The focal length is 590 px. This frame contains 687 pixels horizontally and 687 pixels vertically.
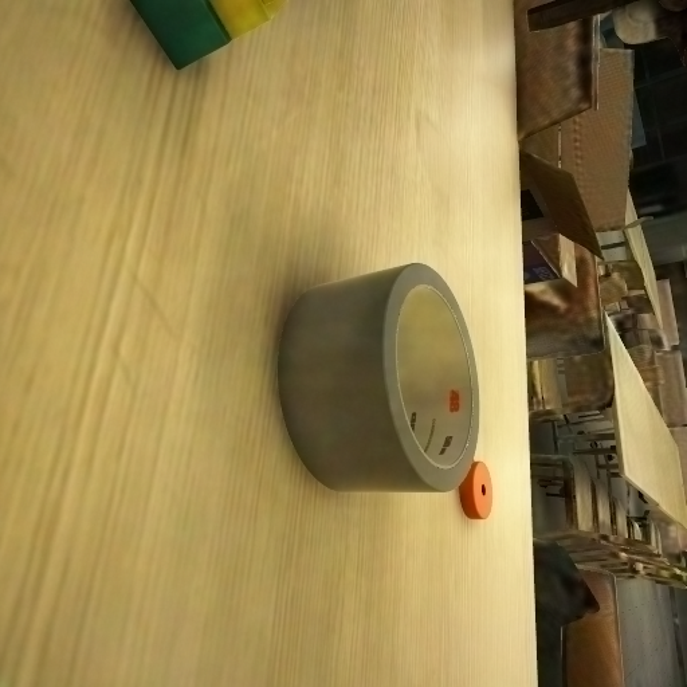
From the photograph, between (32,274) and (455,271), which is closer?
(32,274)

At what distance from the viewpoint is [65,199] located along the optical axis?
0.530 ft

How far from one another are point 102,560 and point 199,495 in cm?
3.7

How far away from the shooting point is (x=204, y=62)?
0.219m

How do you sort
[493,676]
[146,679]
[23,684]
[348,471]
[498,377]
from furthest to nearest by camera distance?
[498,377] > [493,676] > [348,471] > [146,679] > [23,684]

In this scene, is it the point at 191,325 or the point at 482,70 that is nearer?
the point at 191,325

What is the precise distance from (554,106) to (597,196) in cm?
25.9

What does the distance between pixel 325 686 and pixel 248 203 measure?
0.191 metres

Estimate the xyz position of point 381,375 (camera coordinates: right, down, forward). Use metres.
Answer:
(0.013, 0.011, 0.204)

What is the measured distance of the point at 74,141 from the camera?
6.55 inches

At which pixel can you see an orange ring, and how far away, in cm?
(481,509), 36.8 cm

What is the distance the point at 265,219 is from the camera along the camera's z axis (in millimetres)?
237

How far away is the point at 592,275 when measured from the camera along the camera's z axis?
43.16 inches

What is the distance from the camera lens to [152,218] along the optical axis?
18.7 centimetres

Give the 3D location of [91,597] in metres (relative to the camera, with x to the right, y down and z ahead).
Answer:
(-0.065, 0.066, 0.152)

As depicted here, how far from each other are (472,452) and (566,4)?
0.175 meters

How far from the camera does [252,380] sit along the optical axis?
0.217 meters

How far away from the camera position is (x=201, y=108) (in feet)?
0.702
